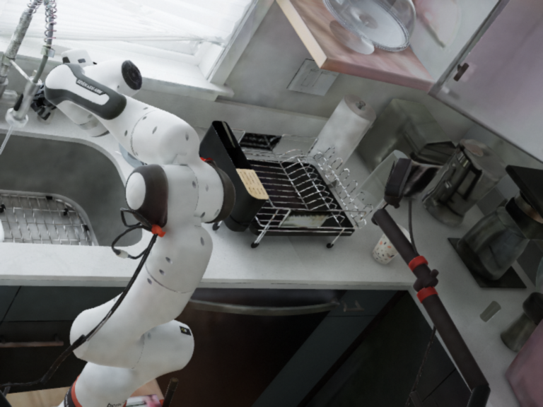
[request] Is the kitchen appliance seen at (466, 169) farther from the camera than the kitchen tap seen at (18, 118)? Answer yes or no.
[reply] Yes.
[request] The surface at (218, 148) — depth, in meters? No need to be exact.
[reply] ~2.6m.
[request] Range to the dish rack seen at (302, 208), in meters? No need to be exact.
[reply] ~2.8m.
[request] Would the surface at (91, 173) be more than 1m from the camera in this shot? Answer yes or no.
[reply] Yes.
[request] Which one is less deep in the scene, the surface at (157, 250) or the surface at (184, 114)?
[reply] The surface at (157, 250).
